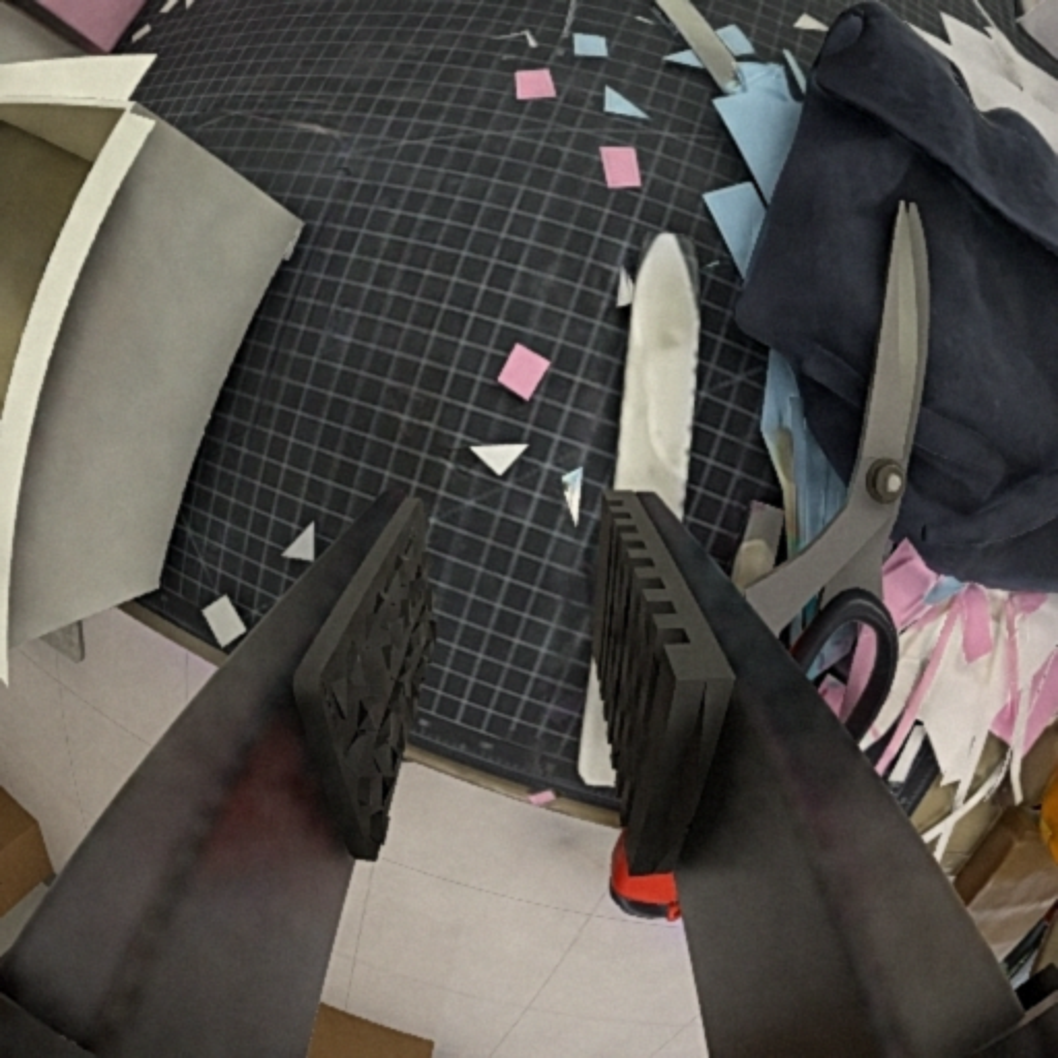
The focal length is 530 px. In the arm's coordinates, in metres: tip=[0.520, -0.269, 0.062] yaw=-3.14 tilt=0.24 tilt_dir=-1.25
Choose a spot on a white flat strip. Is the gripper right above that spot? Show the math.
White flat strip: at (641, 434)
Spot straight below the gripper: (549, 498)
Offset right in the picture ≈ 0.029 m
Offset up in the picture ≈ 0.021 m
Picture right, in the arm's axes = (cos(yaw), sin(yaw)) = (cos(-3.14), sin(-3.14)) = (-1.000, -0.002)
Picture up, in the arm's axes = (-sin(yaw), cos(yaw)) = (0.002, -1.000)
Move = offset right * picture right + offset up * picture up = 0.029 * (-1.000, -0.002) + 0.021 * (0.002, -1.000) = (-0.029, -0.021) m
Goal = tip + move = (0.520, -0.269) + (-0.029, -0.021) = (0.491, -0.290) m
Distance to move = sqrt((-0.029)^2 + (-0.021)^2) = 0.036 m
Lined up (within 0.02 m)? 0.036 >= 0.02, so no
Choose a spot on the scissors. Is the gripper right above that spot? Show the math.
Scissors: at (889, 408)
Spot straight below the gripper: (549, 498)
Offset right in the picture ≈ 0.097 m
Offset up in the picture ≈ 0.032 m
Picture right, in the arm's axes = (cos(yaw), sin(yaw)) = (cos(-3.14), sin(-3.14)) = (-1.000, -0.002)
Picture up, in the arm's axes = (-sin(yaw), cos(yaw)) = (0.002, -1.000)
Move = offset right * picture right + offset up * picture up = 0.097 * (-1.000, -0.002) + 0.032 * (0.002, -1.000) = (-0.097, -0.032) m
Goal = tip + move = (0.520, -0.269) + (-0.097, -0.032) = (0.423, -0.301) m
Distance to move = sqrt((-0.097)^2 + (-0.032)^2) = 0.102 m
Lined up (within 0.02 m)? 0.102 >= 0.02, so no
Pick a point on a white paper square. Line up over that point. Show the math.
White paper square: at (226, 625)
Spot straight below the gripper: (549, 498)
Offset right in the picture ≈ -0.128 m
Offset up in the picture ≈ -0.052 m
Picture right, in the arm's axes = (cos(yaw), sin(yaw)) = (cos(-3.14), sin(-3.14)) = (-1.000, -0.002)
Picture up, in the arm's axes = (-sin(yaw), cos(yaw)) = (0.002, -1.000)
Move = offset right * picture right + offset up * picture up = -0.128 * (-1.000, -0.002) + (-0.052) * (0.002, -1.000) = (0.128, 0.052) m
Goal = tip + move = (0.520, -0.269) + (0.128, 0.052) = (0.648, -0.217) m
Distance to move = sqrt(0.128^2 + 0.052^2) = 0.138 m
Lined up before moving (within 0.02 m)? 0.138 >= 0.02, so no
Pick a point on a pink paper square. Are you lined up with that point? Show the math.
Pink paper square: at (525, 362)
Spot straight below the gripper: (549, 498)
Offset right in the picture ≈ -0.007 m
Offset up in the picture ≈ 0.043 m
Picture right, in the arm's axes = (cos(yaw), sin(yaw)) = (cos(-3.14), sin(-3.14)) = (-1.000, -0.002)
Picture up, in the arm's axes = (-sin(yaw), cos(yaw)) = (0.002, -1.000)
Move = offset right * picture right + offset up * picture up = -0.007 * (-1.000, -0.002) + 0.043 * (0.002, -1.000) = (0.007, -0.043) m
Goal = tip + move = (0.520, -0.269) + (0.007, -0.043) = (0.527, -0.312) m
Distance to move = sqrt(0.007^2 + (-0.043)^2) = 0.044 m
Lined up (within 0.02 m)? 0.044 >= 0.02, so no
